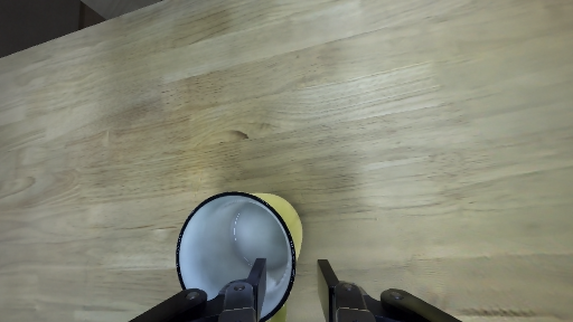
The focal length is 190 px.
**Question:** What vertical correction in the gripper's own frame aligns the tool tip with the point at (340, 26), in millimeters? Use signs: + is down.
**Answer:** -250

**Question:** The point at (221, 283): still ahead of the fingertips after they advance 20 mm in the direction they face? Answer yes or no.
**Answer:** yes

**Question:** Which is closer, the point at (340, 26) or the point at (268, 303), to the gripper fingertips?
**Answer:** point at (268, 303)

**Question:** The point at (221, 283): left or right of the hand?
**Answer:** left

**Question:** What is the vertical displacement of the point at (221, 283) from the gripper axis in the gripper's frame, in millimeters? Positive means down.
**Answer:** 26

